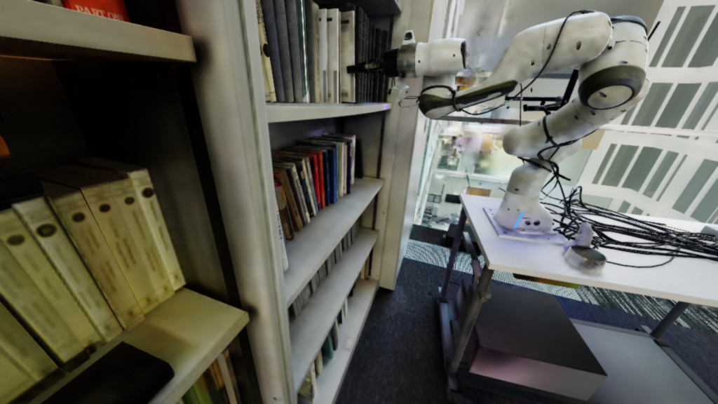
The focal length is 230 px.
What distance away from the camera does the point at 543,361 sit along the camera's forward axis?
973 mm

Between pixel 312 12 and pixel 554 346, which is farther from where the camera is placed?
pixel 554 346

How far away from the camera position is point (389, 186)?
131.0cm

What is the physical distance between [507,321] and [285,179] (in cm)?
123.7

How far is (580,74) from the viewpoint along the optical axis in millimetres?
563

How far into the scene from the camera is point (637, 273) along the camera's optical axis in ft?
2.43

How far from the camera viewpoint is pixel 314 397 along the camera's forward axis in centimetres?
94.2

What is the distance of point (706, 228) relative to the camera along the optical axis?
978mm

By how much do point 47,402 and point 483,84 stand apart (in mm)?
919

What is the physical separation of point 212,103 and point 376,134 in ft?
3.34

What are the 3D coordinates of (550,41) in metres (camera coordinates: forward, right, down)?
(0.519, 0.427, -0.357)

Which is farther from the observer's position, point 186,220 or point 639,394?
point 639,394

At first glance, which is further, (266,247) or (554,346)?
(554,346)

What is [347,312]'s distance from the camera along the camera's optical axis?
53.06 inches

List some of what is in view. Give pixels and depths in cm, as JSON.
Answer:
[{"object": "white journal", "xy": [332, 26], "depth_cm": 67.2}, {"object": "grey book", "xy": [273, 44], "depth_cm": 51.7}, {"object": "dark green book", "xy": [303, 59], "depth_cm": 61.9}, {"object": "silver-grey ring", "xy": [592, 264], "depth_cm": 71.7}]

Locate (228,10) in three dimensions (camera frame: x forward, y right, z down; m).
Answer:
(0.230, -0.129, -0.189)

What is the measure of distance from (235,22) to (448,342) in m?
1.47

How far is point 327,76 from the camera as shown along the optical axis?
730 mm
